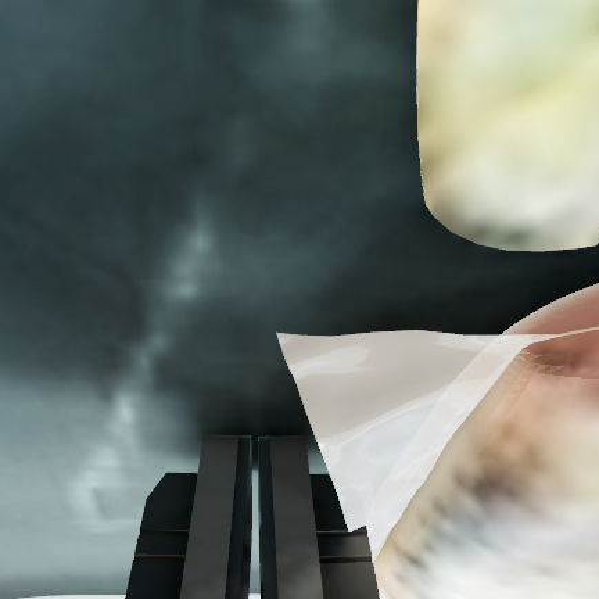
<question>How far ahead of the fingertips, along the gripper's axis, is the spot at (107,569)? Round it.</question>
<answer>3 centimetres</answer>
<question>Does the ray from the fingers go within 3 centimetres of the spot at (107,569)? Write 1 for yes and 0 for no.</question>
<answer>0</answer>
